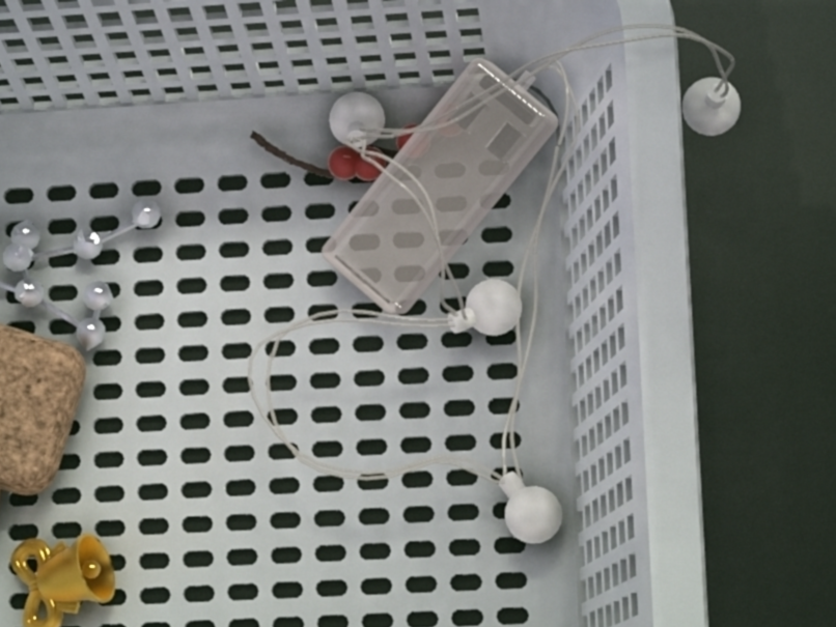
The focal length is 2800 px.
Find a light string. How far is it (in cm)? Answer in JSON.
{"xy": [351, 125], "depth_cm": 83.6}
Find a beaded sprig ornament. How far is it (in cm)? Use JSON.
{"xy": [33, 291], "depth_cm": 84.8}
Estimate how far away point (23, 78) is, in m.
0.876
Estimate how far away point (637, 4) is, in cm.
74.5
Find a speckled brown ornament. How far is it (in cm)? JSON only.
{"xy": [7, 420], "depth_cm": 83.4}
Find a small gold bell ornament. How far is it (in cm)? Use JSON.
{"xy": [83, 579], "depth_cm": 82.5}
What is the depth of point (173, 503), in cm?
84.5
